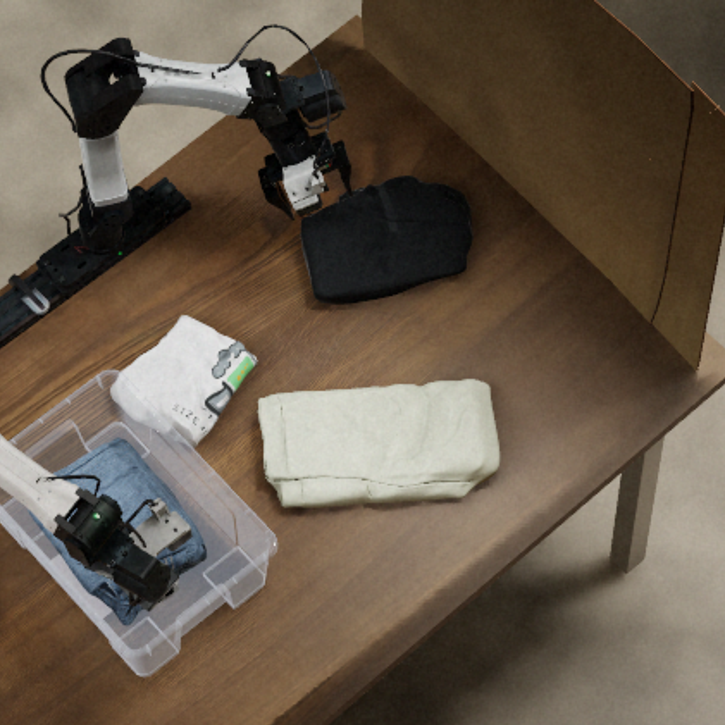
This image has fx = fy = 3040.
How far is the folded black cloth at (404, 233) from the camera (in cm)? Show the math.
Physical span ~ 27.0 cm
Edges: (306, 261), (471, 214)
Span in the image = sqrt((471 - 306)**2 + (261 - 214)**2) = 172 px
Depth = focal length * physical span / span in the image = 3040 * 27.0 / 172 = 477.2 cm
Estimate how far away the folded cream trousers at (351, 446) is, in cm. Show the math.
Physical span ~ 34.6 cm
Edges: (263, 453), (497, 436)
Span in the image = sqrt((497 - 263)**2 + (453 - 436)**2) = 235 px
Depth = focal length * physical span / span in the image = 3040 * 34.6 / 235 = 447.6 cm
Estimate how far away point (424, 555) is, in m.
4.448
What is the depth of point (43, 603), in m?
4.419
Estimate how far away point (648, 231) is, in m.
4.405
